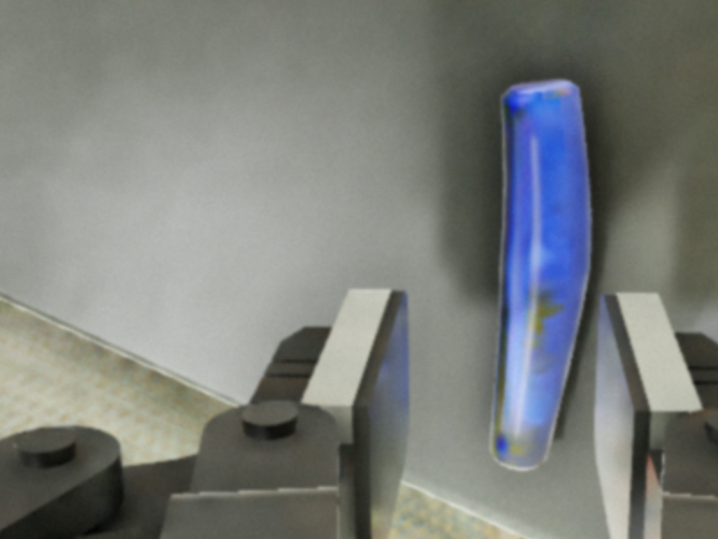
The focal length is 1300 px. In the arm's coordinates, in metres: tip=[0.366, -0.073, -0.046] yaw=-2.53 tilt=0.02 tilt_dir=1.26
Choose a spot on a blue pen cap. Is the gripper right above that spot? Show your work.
Blue pen cap: pixel (541, 157)
Where the gripper would land: (506, 315)
Offset right in the picture ≈ 0.004 m
Offset up in the picture ≈ 0.024 m
Picture right, in the arm's axes = (cos(yaw), sin(yaw)) = (cos(-2.53), sin(-2.53)) = (-0.819, -0.574)
Picture up, in the arm's axes = (-sin(yaw), cos(yaw)) = (0.574, -0.819)
Move = offset right × picture right + offset up × picture up = 0.004 × (-0.819, -0.574) + 0.024 × (0.574, -0.819) = (0.011, -0.022) m
Target = tip + move = (0.366, -0.073) + (0.011, -0.022) = (0.377, -0.095) m
Length of the move = √(0.011² + (-0.022)²) = 0.025 m
Lined up (within 0.02 m)? 0.025 ≥ 0.02, so no
